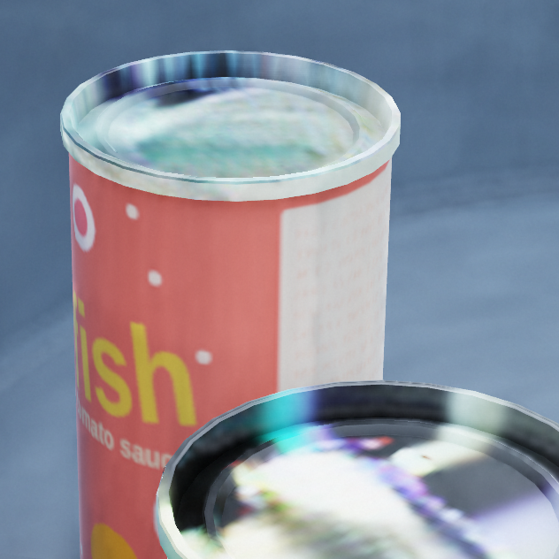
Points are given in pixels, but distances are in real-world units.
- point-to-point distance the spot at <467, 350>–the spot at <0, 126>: 10.4 cm
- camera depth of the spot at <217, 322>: 33.1 cm
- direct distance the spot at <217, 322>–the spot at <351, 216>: 2.5 cm
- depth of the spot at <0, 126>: 44.5 cm
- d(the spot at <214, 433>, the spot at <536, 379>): 19.9 cm
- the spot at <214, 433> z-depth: 26.0 cm
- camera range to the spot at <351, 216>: 33.2 cm
